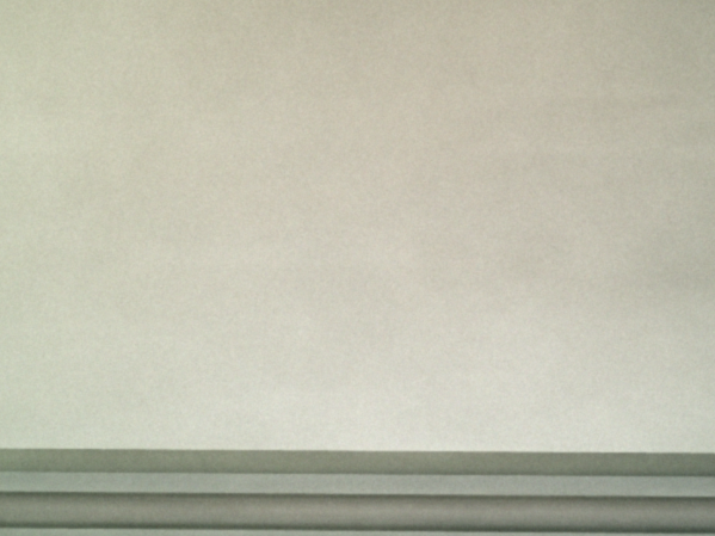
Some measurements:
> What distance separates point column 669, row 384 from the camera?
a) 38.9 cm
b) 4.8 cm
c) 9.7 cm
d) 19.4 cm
c
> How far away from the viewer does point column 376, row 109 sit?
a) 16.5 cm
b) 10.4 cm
b
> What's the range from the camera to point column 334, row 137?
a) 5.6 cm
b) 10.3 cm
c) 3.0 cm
b
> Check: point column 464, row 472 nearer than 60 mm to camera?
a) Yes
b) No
b
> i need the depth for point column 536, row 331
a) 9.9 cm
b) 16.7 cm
a
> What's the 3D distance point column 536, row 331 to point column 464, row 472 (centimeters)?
1.5 cm.
